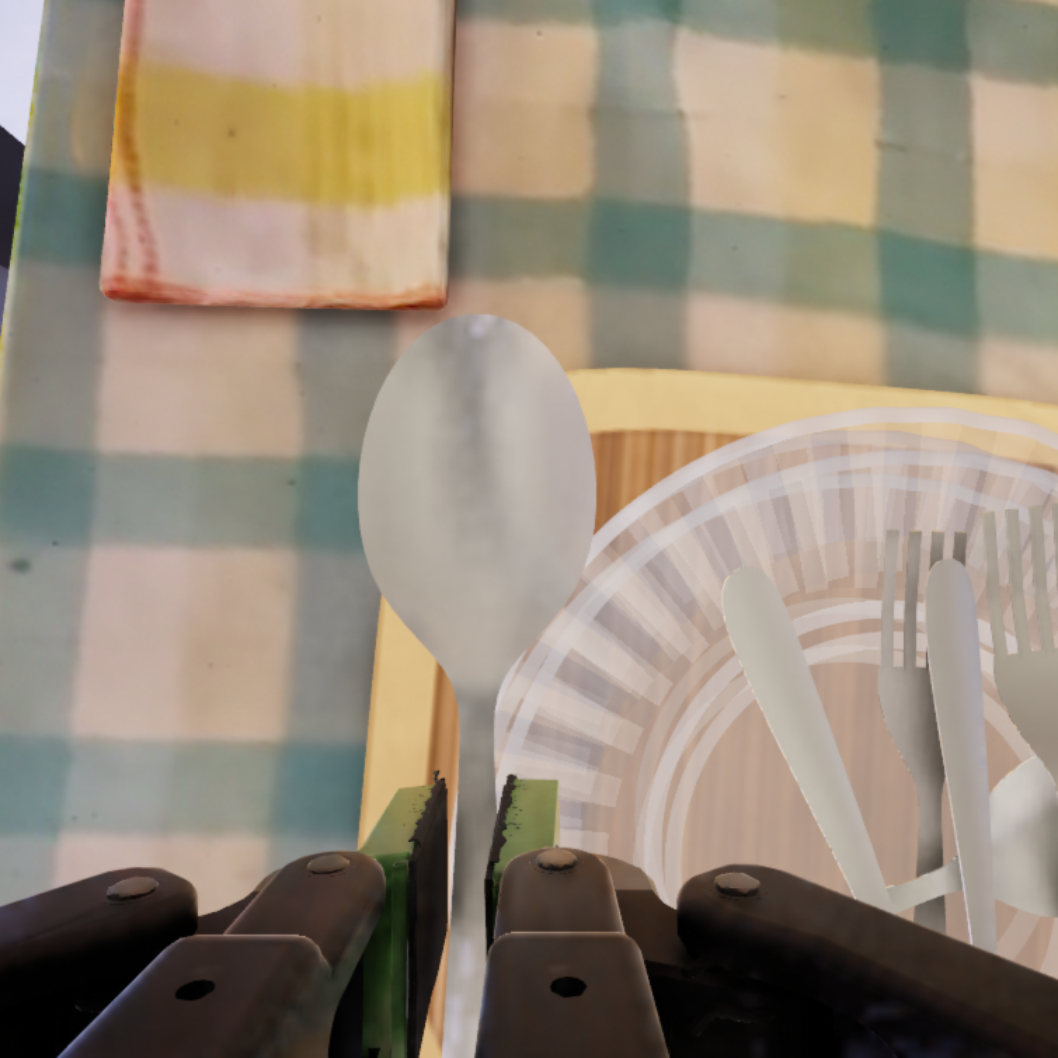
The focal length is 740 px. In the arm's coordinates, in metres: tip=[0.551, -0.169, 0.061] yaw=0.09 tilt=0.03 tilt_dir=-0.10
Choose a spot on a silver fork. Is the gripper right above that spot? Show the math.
Silver fork: at (1054, 714)
Where the gripper would land: (491, 754)
Offset right in the image ≈ 0.131 m
Offset up in the image ≈ 0.009 m
Image right, in the arm's axes = (cos(yaw), sin(yaw)) = (cos(0.09), sin(0.09)) = (0.996, 0.090)
Image up, in the arm's axes = (-sin(yaw), cos(yaw)) = (-0.090, 0.996)
Move = offset right × image right + offset up × image up = 0.131 × (0.996, 0.090) + 0.009 × (-0.090, 0.996) = (0.130, 0.021) m
Target = tip + move = (0.551, -0.169) + (0.130, 0.021) = (0.681, -0.148) m
Distance to move = √(0.130² + 0.021²) = 0.132 m
Lined up (within 0.02 m)? 0.132 ≥ 0.02, so no
